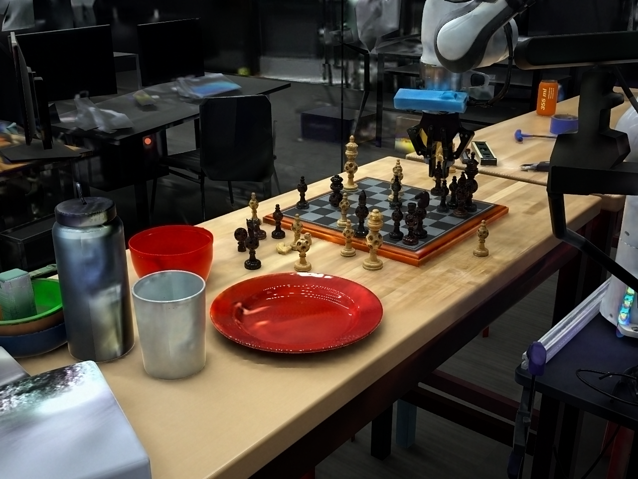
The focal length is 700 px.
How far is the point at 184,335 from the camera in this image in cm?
88.9

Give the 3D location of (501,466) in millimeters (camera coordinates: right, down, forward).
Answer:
(583, 723, 2241)

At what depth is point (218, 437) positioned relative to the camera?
31.53 inches

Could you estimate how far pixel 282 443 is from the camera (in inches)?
32.69

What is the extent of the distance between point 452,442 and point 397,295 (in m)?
1.381

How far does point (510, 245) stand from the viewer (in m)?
1.351

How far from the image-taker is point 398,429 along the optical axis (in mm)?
2322

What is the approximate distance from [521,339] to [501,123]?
3.474ft

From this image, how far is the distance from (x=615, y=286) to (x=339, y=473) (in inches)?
50.45

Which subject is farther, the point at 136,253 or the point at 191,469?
the point at 136,253

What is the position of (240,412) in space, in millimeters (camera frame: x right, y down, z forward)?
(-94, 208, 846)

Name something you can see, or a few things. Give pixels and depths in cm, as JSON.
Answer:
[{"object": "dark water bottle", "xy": [97, 256], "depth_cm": 89.7}, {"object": "red plate", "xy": [264, 323], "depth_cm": 104.7}, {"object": "light grey cup", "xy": [166, 308], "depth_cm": 86.6}]

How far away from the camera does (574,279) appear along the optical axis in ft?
5.487

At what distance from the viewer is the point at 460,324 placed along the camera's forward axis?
1.211 metres

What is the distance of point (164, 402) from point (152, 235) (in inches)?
16.13

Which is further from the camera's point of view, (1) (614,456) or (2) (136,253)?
(1) (614,456)

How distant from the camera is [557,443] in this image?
1.868 m

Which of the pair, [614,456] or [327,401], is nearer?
[327,401]
